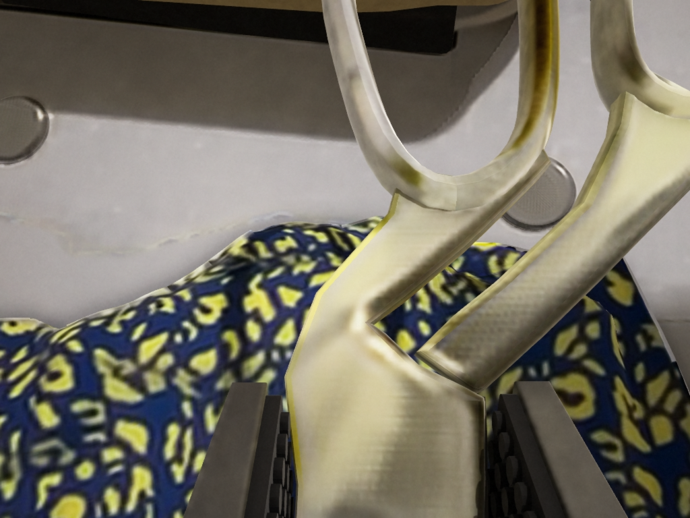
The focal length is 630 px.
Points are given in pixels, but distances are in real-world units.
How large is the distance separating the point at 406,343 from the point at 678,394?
0.08 meters

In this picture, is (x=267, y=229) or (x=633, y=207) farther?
(x=267, y=229)

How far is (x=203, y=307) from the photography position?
0.17 meters

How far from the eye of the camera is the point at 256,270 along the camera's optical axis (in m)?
0.18

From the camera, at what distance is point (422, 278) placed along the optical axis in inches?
3.35

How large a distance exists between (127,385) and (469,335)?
11.8 cm

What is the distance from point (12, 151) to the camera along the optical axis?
218mm

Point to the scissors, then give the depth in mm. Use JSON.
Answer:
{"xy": [393, 463], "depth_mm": 78}

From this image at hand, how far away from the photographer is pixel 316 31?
24.0 cm

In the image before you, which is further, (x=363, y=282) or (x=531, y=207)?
(x=531, y=207)

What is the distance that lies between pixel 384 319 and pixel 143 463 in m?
0.08

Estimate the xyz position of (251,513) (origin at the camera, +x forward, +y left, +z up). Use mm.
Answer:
(62, 9, -25)

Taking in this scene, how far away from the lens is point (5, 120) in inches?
8.71

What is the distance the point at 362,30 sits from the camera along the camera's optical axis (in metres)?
0.23

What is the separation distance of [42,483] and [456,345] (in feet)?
0.45

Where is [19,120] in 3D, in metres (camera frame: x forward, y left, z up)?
(0.221, 0.114, 0.049)

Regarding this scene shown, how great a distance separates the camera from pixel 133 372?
6.73 inches

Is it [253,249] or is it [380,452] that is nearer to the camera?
[380,452]
